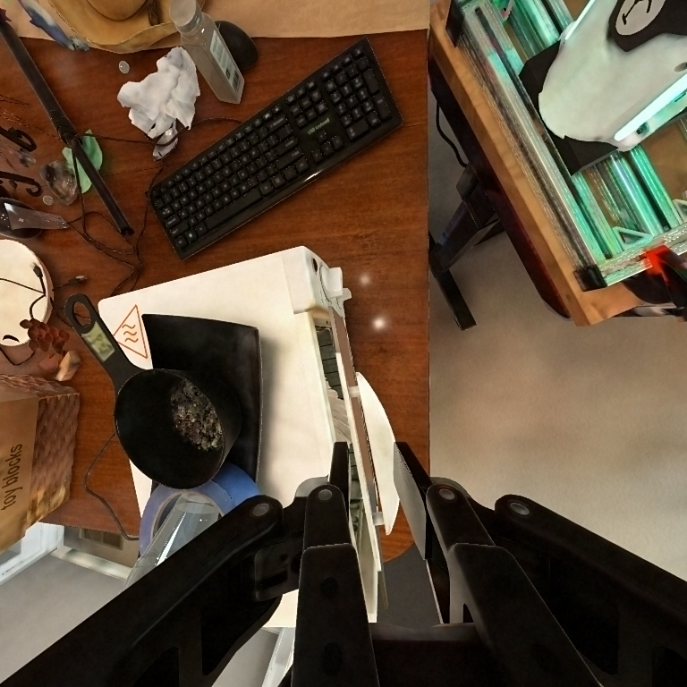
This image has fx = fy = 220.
The depth of the surface at (479, 89) is 373 mm.
The distance from the camera to the bottle located at (208, 59) is 334 mm.
Taking depth into account, the black keyboard located at (225, 195) and the black pan located at (155, 451) are 413 mm apart.
The black pan located at (155, 451) appears at a camera distance of 177 mm.
The depth at the black keyboard located at (225, 195) is 394 mm.
The camera is separated from the crumpled white paper located at (167, 105) by 384 mm.
With the surface at (583, 115) set to zero depth, the surface at (179, 50) sits at 82 mm.
The picture puts the surface at (144, 182) at a depth of 439 mm.
